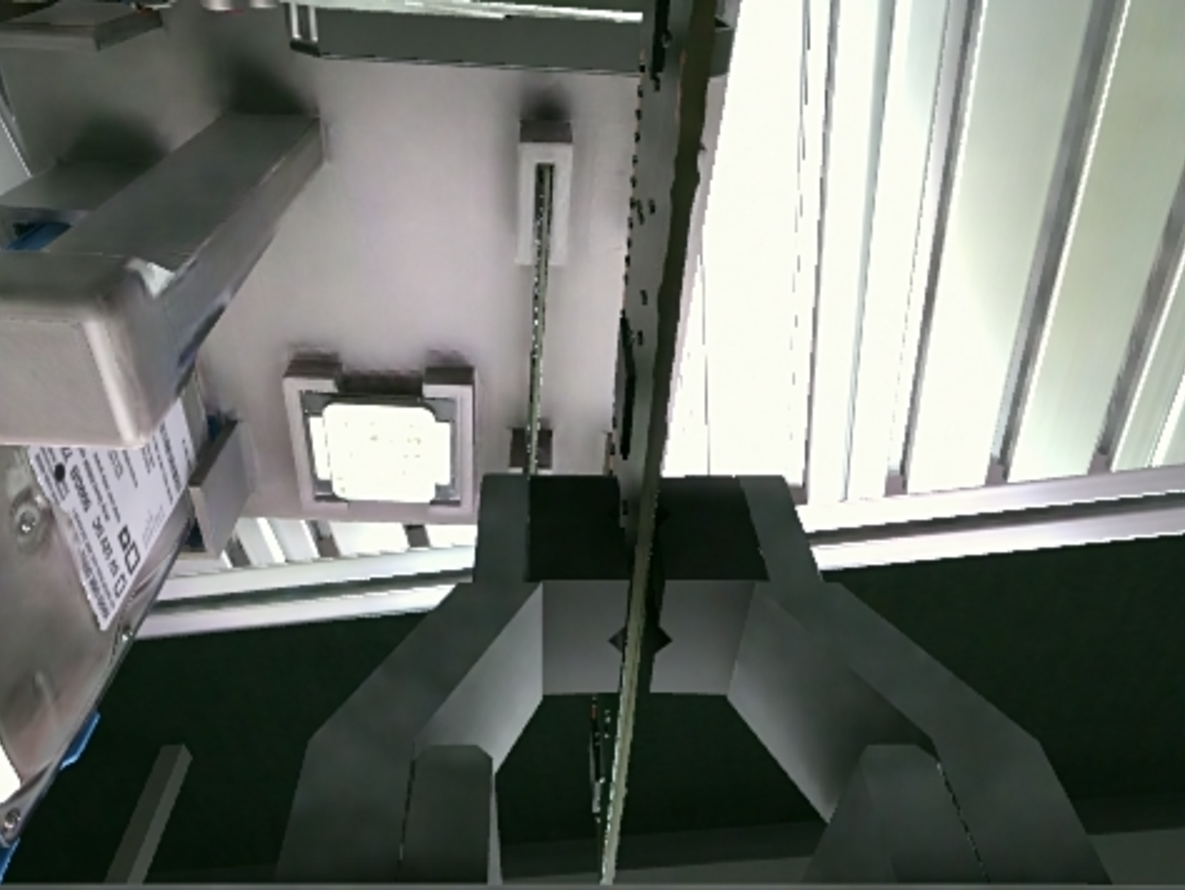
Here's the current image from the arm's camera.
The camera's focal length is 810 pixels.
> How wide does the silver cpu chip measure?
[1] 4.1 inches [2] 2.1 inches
2
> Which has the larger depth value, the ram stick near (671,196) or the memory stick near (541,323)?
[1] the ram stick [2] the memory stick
2
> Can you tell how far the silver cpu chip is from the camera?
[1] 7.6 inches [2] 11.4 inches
2
